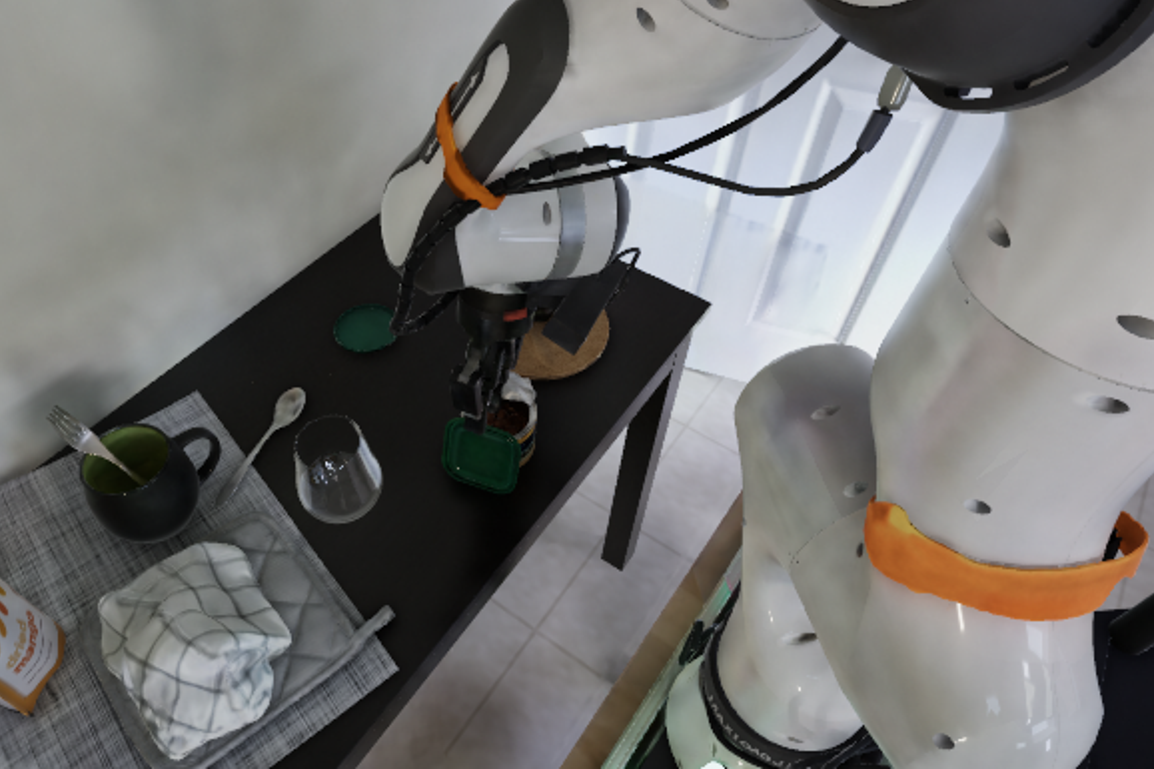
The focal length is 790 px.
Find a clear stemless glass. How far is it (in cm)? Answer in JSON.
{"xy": [328, 454], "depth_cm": 88.3}
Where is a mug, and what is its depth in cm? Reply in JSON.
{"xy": [118, 512], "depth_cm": 77.0}
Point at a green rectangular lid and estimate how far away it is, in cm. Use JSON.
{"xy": [490, 472], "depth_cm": 88.3}
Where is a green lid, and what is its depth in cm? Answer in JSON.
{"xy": [354, 336], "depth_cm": 104.2}
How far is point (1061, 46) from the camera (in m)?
0.21
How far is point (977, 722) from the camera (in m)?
0.34
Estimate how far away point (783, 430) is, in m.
0.45
